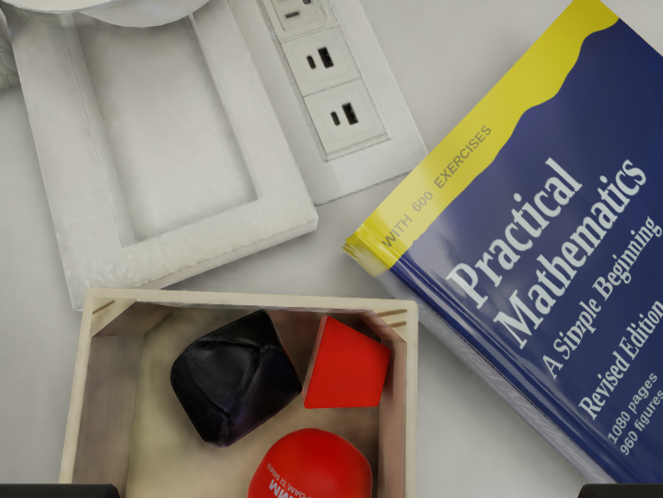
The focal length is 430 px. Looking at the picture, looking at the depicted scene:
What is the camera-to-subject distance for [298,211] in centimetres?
21.3

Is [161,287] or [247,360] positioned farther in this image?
[161,287]

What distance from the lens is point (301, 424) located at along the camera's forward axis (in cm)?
21.8

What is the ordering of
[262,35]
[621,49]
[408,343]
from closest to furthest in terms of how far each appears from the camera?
1. [408,343]
2. [621,49]
3. [262,35]

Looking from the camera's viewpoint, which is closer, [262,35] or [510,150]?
[510,150]

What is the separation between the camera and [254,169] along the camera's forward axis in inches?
8.48

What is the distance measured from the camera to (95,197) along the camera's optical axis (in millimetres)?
207

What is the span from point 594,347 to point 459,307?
0.212ft

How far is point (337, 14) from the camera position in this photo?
10.34 inches

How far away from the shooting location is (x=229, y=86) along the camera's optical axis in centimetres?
22.2

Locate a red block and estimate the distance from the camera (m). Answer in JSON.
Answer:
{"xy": [337, 367], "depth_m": 0.187}

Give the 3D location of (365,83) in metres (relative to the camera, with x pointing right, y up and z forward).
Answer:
(0.020, 0.099, 0.256)

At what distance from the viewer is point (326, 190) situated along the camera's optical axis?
243 millimetres

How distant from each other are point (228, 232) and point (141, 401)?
0.095 m

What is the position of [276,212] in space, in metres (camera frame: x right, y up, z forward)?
(-0.027, 0.018, 0.213)

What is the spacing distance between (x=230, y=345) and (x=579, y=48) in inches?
8.85

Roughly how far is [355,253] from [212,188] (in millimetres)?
83

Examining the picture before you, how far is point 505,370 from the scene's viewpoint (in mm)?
187
